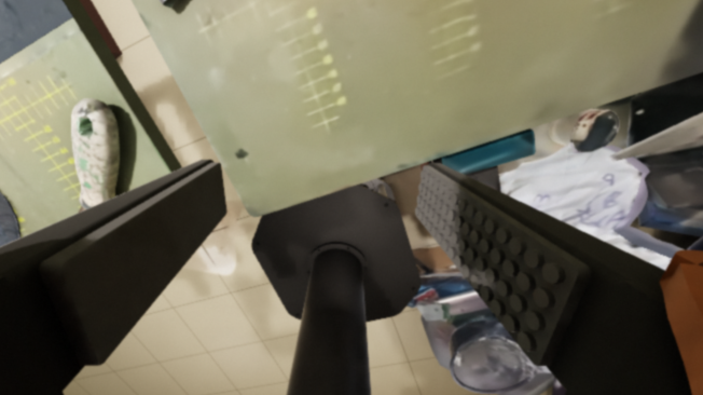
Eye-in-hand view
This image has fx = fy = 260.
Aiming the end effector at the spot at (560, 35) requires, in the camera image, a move up.
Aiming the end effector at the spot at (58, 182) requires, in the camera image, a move down.
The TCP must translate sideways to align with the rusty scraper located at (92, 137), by 17.6 cm left.
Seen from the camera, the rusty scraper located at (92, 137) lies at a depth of 20.3 cm.
